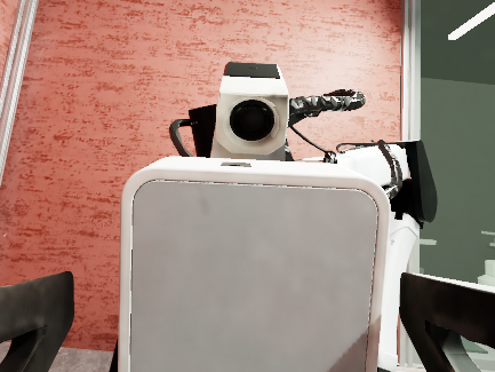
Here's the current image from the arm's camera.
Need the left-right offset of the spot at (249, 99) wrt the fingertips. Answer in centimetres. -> right by 0.4
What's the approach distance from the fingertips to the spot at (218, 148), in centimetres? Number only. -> 7.5
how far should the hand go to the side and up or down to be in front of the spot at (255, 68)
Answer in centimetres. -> right by 0.8, up by 7.9
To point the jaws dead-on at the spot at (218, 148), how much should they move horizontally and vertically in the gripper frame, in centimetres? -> left by 1.1, up by 3.8
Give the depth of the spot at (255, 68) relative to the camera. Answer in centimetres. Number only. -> 15.2
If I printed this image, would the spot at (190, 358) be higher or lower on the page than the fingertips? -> lower
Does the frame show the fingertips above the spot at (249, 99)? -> no
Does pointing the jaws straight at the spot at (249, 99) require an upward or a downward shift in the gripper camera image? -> up
